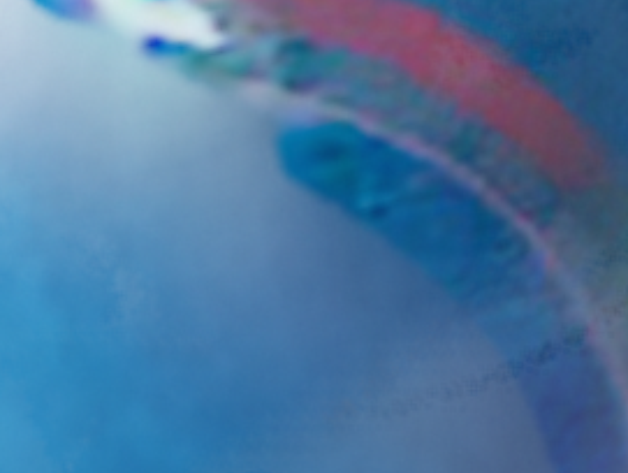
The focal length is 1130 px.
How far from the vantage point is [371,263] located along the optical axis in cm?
17.0

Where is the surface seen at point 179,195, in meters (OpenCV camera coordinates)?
(-0.019, -0.006, 0.163)

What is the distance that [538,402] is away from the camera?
0.18 metres

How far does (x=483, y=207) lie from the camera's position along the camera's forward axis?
179mm

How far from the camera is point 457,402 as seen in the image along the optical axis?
17.4 cm

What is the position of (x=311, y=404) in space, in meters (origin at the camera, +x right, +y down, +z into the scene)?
(0.000, 0.025, 0.165)

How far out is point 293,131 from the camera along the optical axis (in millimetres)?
170

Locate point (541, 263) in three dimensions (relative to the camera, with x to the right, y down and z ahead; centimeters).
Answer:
(3.5, 0.4, 18.2)

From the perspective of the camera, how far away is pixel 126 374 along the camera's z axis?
0.521 ft

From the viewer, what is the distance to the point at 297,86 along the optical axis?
171 mm

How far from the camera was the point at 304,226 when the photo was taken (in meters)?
0.17

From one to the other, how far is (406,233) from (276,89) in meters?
0.03

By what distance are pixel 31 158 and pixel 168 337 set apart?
0.03m

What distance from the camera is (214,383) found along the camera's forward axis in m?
0.16
